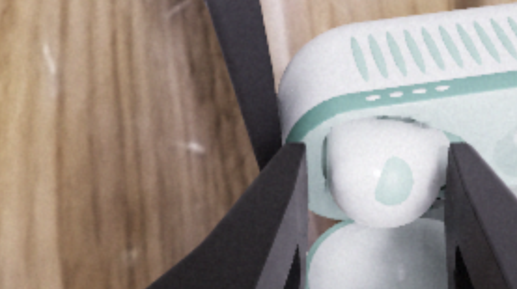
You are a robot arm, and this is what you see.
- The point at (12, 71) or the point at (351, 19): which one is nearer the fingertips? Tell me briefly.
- Looks like the point at (351, 19).
